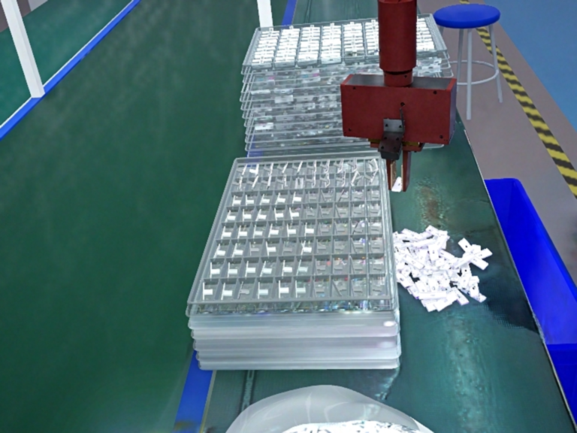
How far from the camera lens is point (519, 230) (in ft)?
6.24

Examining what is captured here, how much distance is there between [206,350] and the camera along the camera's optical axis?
0.81 metres

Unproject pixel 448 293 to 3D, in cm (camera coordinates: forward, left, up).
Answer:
(90.1, -21.6, -10.4)

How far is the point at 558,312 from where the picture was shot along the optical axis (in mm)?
1591

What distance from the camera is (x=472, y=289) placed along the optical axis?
0.91m

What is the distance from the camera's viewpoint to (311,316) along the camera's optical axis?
77.3cm

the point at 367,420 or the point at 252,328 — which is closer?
the point at 367,420

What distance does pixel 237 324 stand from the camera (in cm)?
78.7

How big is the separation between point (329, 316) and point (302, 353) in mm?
66

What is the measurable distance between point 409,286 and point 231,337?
0.874 ft

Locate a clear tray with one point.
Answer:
[260, 357]

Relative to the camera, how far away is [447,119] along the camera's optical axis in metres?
0.83

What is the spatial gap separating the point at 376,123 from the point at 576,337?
35.17 inches

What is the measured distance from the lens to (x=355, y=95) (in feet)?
2.82

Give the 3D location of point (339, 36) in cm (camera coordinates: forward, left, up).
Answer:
(134.5, -10.3, 36.4)

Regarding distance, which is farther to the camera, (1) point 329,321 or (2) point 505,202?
(2) point 505,202

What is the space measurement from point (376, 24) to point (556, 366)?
31.97 inches
